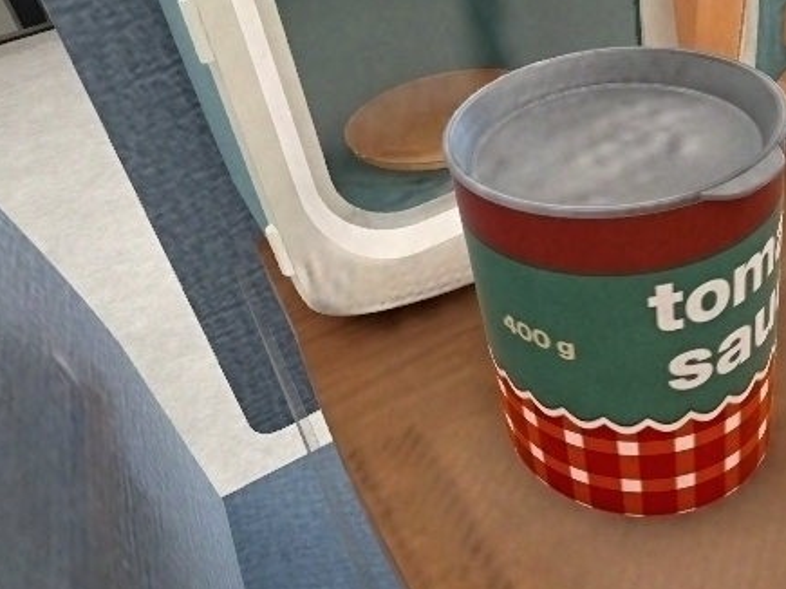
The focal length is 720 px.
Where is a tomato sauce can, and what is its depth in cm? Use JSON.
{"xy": [580, 228], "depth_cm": 11.8}
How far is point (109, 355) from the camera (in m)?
0.374
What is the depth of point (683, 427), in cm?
14.1
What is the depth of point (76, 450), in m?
0.271
